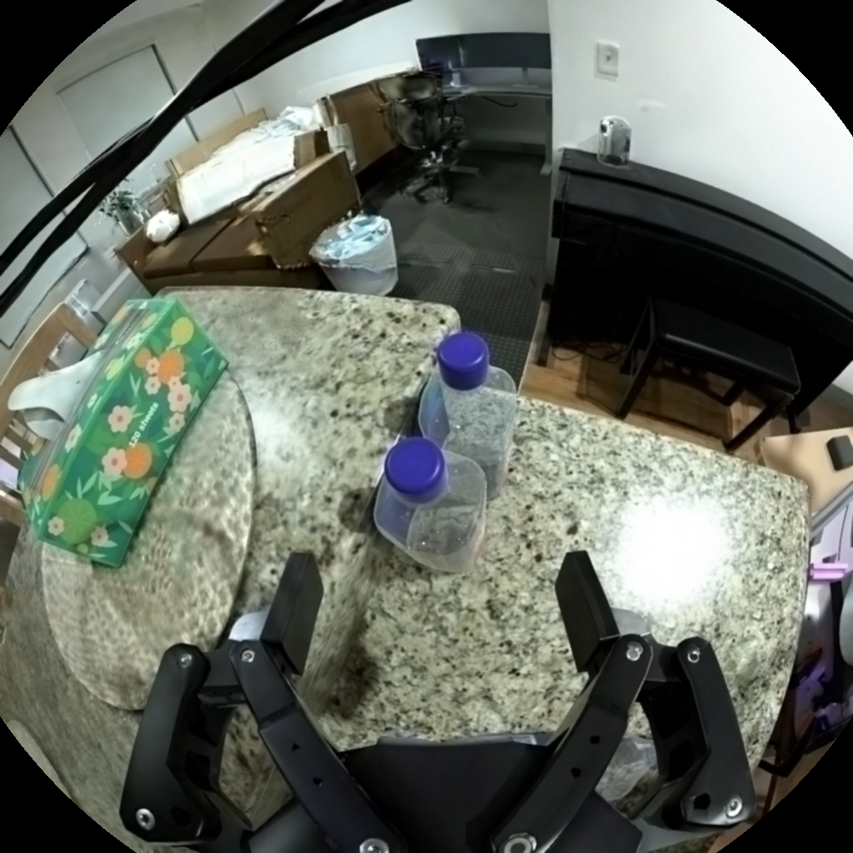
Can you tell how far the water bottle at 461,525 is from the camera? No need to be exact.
7 inches
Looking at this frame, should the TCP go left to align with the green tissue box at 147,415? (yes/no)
yes
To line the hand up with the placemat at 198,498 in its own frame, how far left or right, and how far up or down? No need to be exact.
left by 7 inches / down by 2 inches
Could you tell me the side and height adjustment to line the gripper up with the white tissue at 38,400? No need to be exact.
left by 13 inches / up by 2 inches
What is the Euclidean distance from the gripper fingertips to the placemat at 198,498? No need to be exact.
9 inches
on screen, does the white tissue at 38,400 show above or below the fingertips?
above
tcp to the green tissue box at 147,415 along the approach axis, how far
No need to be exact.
5 inches
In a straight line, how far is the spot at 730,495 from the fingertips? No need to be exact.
14 inches
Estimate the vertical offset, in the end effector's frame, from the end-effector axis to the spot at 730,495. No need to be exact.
down by 4 inches
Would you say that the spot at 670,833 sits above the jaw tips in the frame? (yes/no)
no
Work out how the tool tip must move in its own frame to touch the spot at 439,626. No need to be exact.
right by 0 inches / down by 7 inches / forward by 3 inches
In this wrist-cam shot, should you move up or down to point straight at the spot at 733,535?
down
